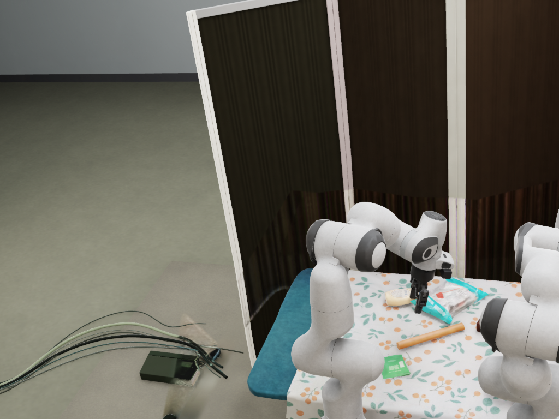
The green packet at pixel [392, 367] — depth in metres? 2.48
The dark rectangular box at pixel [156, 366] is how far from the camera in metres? 3.68
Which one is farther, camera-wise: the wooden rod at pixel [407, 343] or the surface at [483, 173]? surface at [483, 173]
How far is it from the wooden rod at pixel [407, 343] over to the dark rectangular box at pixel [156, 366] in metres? 1.55
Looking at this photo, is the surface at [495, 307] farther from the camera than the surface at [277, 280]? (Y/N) N
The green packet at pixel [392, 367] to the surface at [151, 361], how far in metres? 1.60
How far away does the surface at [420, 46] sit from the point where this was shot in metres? 2.74
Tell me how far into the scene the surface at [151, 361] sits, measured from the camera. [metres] 3.72
